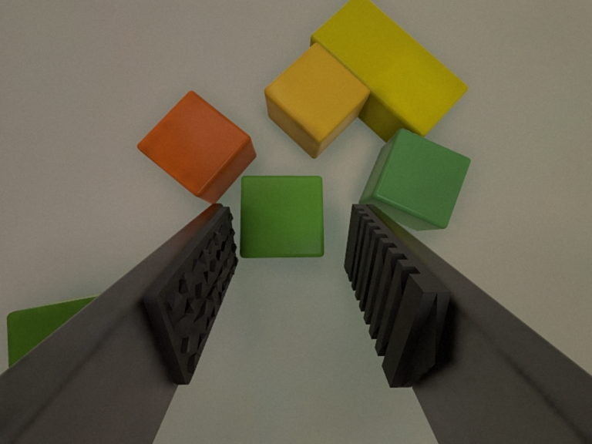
[INFO] spatial distance the small yellow-orange block @ [324, 85] to the small orange block @ [176, 144]: 5.7 cm
[INFO] width of the small green block @ [297, 213]: 2.8 cm
